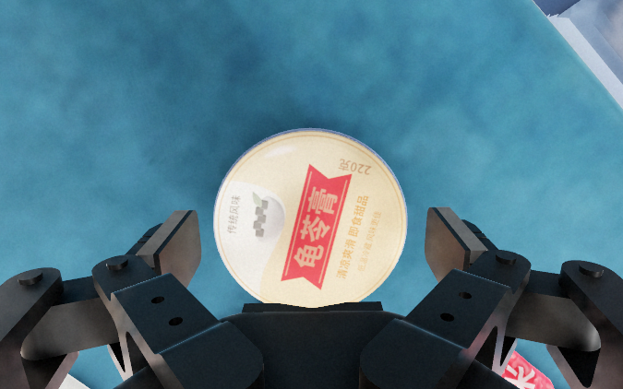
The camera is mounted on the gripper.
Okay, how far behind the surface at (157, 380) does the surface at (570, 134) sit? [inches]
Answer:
about 5.0 in
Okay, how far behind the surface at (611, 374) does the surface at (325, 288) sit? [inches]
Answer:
about 3.3 in
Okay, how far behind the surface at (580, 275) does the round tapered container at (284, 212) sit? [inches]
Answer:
about 2.3 in
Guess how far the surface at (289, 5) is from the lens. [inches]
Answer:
about 7.2 in
